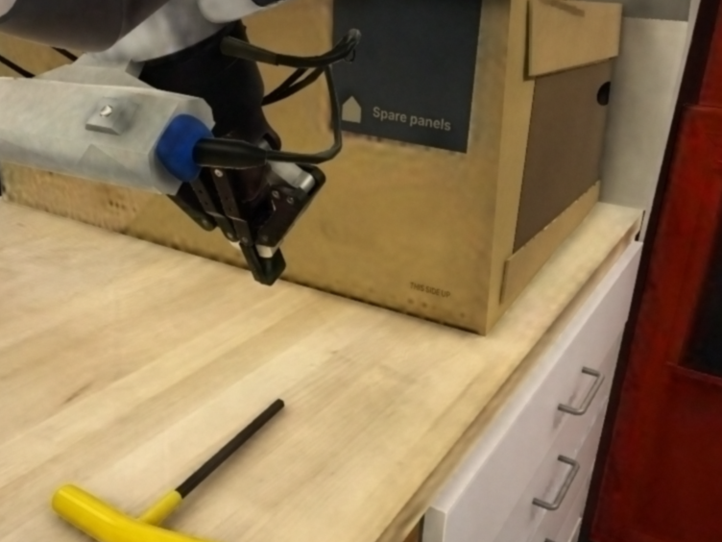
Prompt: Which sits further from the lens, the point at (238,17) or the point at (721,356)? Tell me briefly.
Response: the point at (721,356)

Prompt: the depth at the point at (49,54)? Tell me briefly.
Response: 921 mm from the camera.

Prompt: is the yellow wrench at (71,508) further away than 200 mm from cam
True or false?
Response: true

